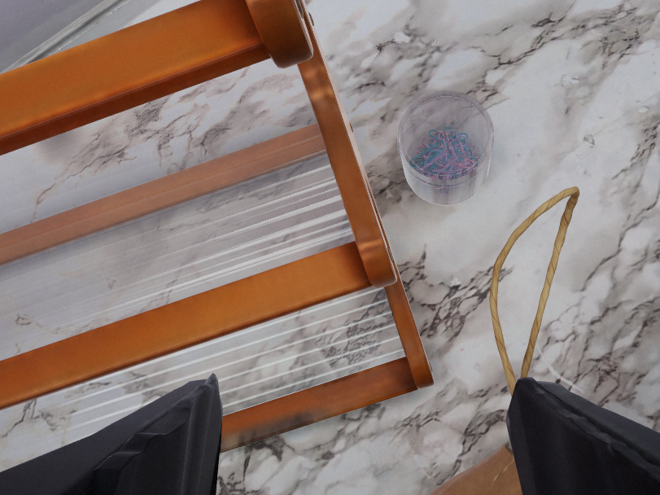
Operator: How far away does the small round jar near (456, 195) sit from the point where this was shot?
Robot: around 17.3 in
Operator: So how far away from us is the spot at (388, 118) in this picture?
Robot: around 19.1 in
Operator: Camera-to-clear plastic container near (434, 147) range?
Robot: around 16.3 in
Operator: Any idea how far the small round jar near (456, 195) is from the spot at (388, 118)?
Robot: around 3.3 in
